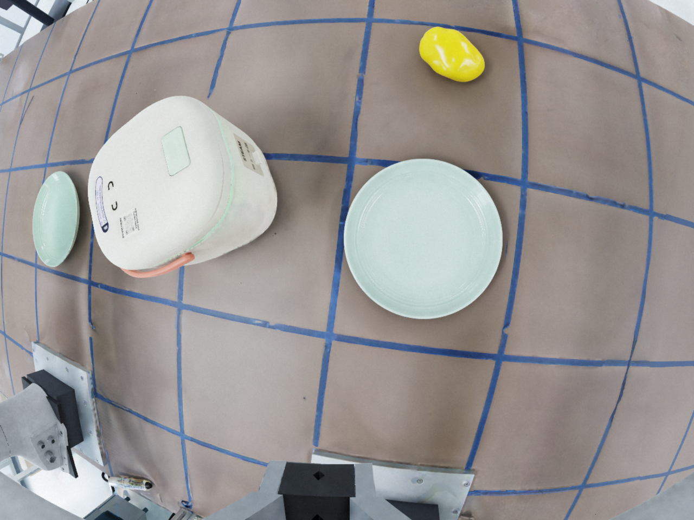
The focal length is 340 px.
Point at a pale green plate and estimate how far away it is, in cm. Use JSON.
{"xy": [426, 239], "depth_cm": 41.8}
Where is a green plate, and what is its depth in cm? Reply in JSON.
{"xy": [63, 219], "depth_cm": 52.1}
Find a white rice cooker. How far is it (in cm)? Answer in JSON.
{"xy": [176, 208], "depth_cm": 27.5}
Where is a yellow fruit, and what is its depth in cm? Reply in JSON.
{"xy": [462, 55], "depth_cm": 36.1}
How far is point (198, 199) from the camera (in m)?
0.27
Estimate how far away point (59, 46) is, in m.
0.55
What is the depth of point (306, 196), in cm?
44.9
